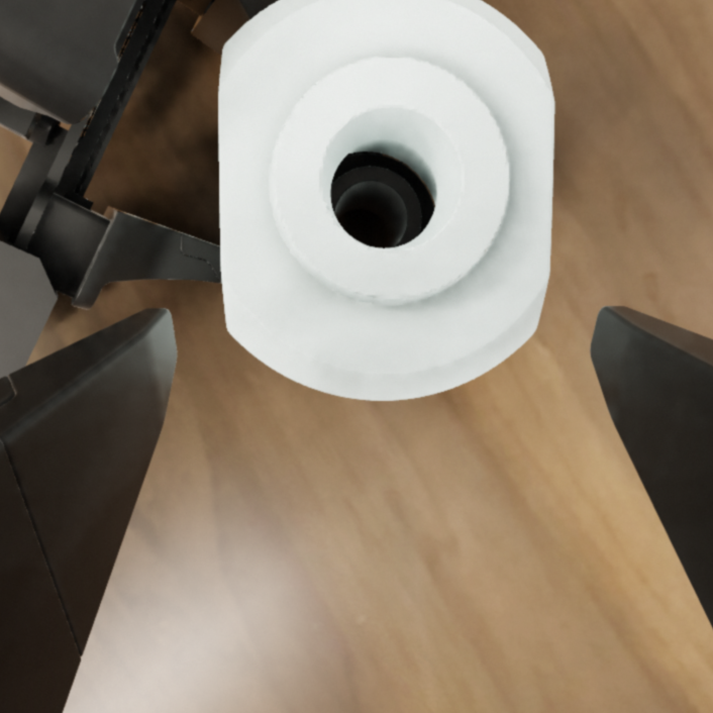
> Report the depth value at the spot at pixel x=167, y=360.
4.3 in.
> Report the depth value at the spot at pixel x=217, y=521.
9.3 in.
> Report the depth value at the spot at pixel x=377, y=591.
9.5 in.
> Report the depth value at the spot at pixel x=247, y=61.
5.1 in.
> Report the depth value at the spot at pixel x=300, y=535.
9.4 in.
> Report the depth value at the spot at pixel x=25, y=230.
6.4 in.
